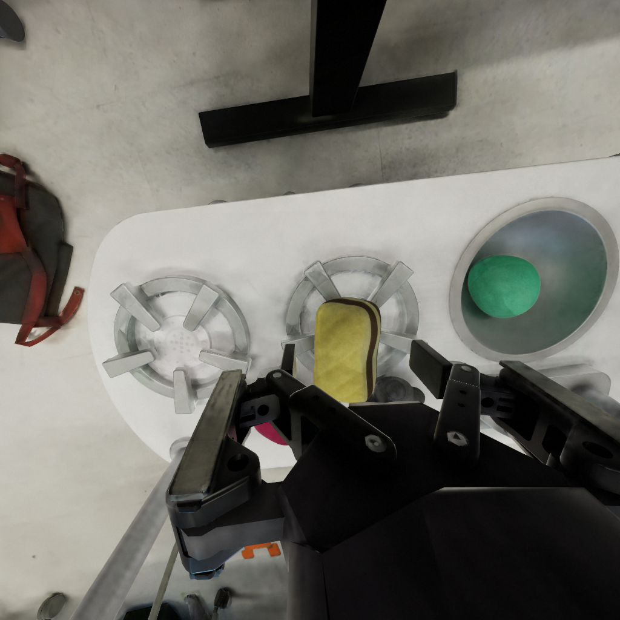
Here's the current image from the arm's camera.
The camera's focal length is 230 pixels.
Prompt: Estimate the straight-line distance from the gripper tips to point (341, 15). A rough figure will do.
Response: 44 cm

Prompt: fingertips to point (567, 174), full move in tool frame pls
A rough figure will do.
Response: Right by 20 cm, up by 13 cm, forward by 7 cm

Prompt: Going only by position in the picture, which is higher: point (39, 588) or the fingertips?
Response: The fingertips

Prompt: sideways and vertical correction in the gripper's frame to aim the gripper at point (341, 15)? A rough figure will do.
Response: Right by 2 cm, up by 36 cm

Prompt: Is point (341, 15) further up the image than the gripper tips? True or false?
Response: True

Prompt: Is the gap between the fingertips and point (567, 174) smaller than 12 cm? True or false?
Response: False

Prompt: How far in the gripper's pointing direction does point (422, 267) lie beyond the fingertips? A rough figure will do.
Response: 7 cm

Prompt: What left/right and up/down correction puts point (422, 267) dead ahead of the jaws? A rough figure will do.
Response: Right by 8 cm, up by 5 cm

